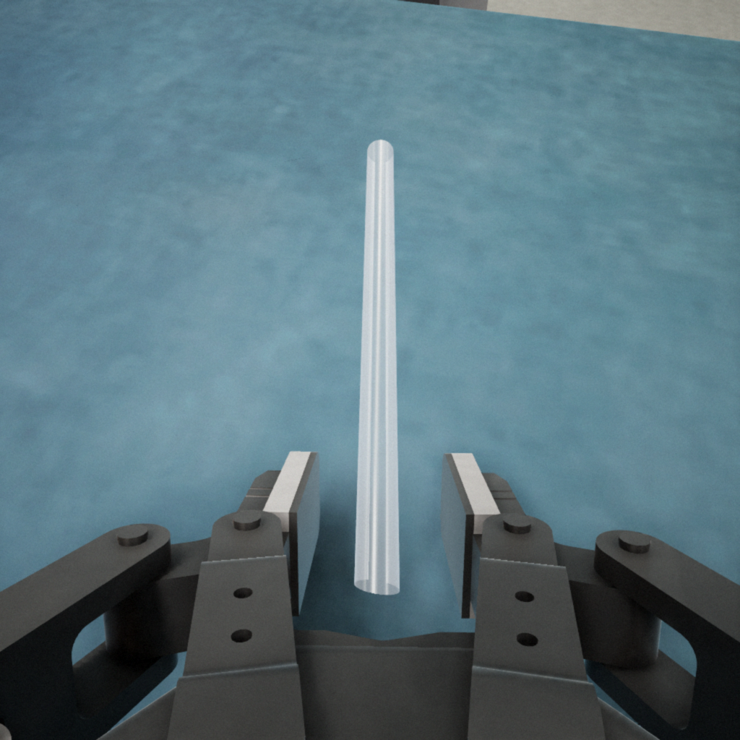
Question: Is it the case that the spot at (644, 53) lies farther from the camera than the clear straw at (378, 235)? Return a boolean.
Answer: true

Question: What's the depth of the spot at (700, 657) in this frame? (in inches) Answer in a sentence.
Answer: The estimated depth of the spot at (700, 657) from the camera is 3.4 inches.

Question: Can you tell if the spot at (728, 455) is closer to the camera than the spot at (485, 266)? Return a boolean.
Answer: true

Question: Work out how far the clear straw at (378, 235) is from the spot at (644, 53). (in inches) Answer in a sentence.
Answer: The actual distance between the clear straw at (378, 235) and the spot at (644, 53) is close to 8.0 inches.

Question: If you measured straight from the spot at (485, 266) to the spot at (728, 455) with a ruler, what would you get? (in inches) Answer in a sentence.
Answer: A straight line from the spot at (485, 266) to the spot at (728, 455) would be 3.9 inches long.

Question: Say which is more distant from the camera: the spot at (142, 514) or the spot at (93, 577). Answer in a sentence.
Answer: Of the pair the spot at (142, 514) and the spot at (93, 577), the one farther out is the spot at (142, 514).

